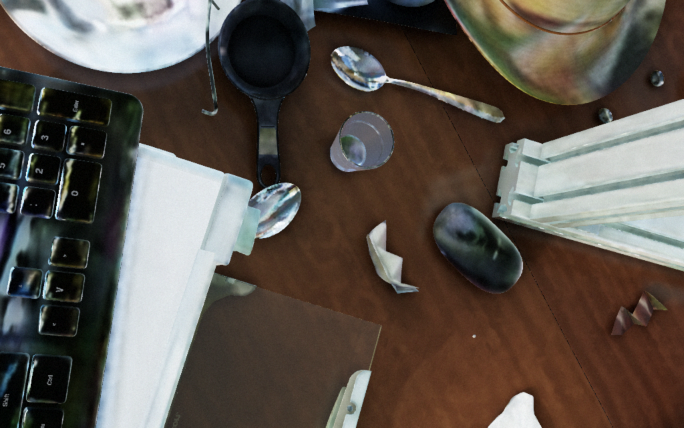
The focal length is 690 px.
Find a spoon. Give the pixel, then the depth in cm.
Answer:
(349,61), 67.2 cm

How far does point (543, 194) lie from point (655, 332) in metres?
0.230

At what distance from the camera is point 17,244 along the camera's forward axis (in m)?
0.383

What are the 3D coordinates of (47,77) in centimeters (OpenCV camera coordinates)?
(-17.0, -7.9, 39.7)

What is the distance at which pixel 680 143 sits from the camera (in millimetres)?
499

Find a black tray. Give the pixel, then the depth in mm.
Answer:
[433,15], 689 mm

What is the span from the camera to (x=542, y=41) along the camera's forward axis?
686mm

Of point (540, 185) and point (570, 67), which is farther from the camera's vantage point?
point (570, 67)

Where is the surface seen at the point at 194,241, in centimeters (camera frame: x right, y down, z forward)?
(-9.1, 1.7, 42.5)

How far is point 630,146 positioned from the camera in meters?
0.552

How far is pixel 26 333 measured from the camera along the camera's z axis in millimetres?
382

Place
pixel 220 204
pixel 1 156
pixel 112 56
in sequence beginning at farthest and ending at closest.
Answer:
pixel 112 56 → pixel 220 204 → pixel 1 156

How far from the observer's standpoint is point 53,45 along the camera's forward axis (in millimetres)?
577

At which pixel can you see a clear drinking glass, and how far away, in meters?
[362, 151], 0.665 meters

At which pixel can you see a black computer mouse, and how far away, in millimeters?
(460, 236), 661 millimeters

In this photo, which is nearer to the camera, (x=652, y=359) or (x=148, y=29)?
(x=148, y=29)

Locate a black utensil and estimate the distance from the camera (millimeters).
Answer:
[257, 53], 643 millimeters

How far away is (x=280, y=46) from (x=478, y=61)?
0.213 m

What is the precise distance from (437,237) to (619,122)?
0.651 ft

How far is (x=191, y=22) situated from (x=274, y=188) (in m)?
0.169

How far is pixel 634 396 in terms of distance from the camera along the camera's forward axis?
0.738m

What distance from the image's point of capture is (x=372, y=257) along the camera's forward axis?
664mm
